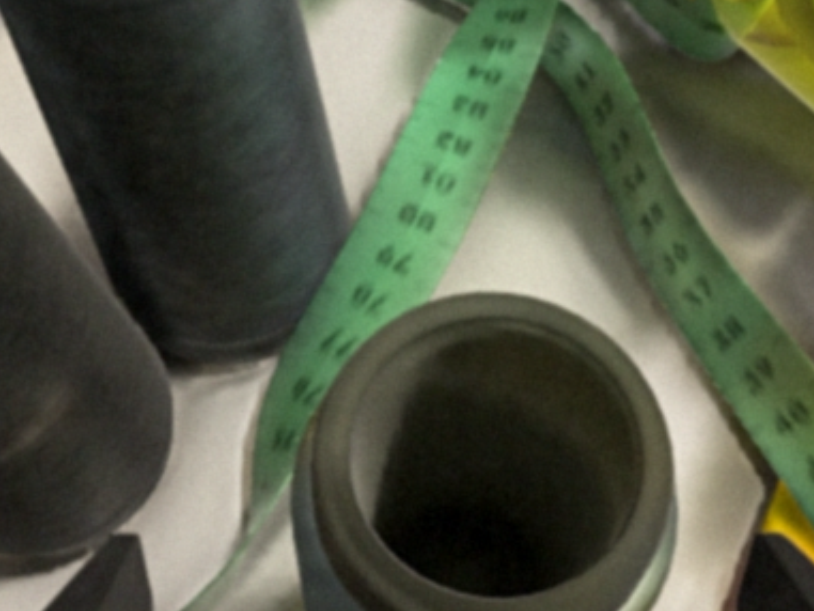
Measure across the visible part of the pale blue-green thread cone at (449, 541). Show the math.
True size ≈ 3.5 cm
Edges: (297, 566), (678, 504)
Size in the image = √((678 - 297)² + (566 - 504)²) = 386 px
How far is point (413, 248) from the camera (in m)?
0.213
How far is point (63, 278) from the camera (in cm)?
15.4
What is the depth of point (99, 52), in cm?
13.8
